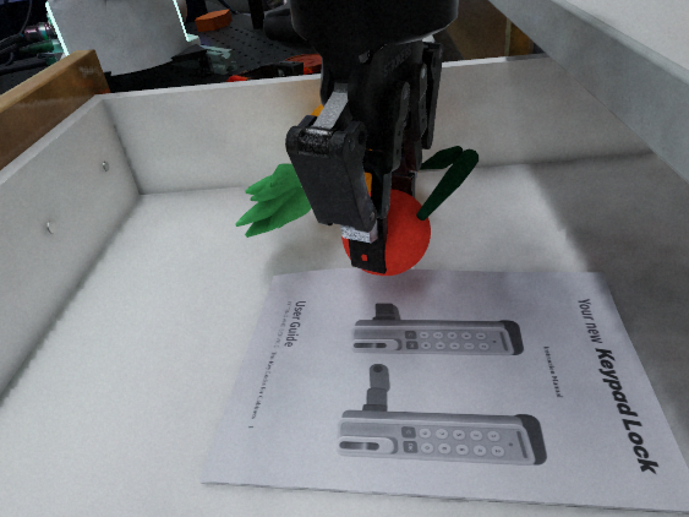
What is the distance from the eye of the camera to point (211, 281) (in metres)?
0.368

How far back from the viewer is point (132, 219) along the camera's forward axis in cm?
45.2

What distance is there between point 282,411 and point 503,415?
11.0cm

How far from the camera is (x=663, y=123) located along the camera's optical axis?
0.174m

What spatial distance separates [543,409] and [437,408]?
51mm

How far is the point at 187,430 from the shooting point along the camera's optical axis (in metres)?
0.266

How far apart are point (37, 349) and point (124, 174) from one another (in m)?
0.190

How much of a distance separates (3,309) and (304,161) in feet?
0.721

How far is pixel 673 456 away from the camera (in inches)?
8.86

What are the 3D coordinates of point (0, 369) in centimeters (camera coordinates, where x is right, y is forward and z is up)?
(-20.1, 30.2, -6.5)

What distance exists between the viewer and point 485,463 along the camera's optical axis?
9.11 inches

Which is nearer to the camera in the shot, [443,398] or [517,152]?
[443,398]

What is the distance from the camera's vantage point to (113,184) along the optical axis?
44.3 centimetres

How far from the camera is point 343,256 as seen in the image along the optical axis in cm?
37.5

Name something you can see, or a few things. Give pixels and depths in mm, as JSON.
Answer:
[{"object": "red plush fruit", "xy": [404, 211], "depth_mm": 285}, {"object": "instruction booklet", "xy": [484, 428], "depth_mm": 246}, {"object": "orange plush pineapple", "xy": [272, 200], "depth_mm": 339}]

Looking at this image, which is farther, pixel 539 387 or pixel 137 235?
pixel 137 235

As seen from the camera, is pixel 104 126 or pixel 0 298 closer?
pixel 0 298

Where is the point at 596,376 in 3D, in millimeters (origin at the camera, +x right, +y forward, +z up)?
(128, 263, -60)
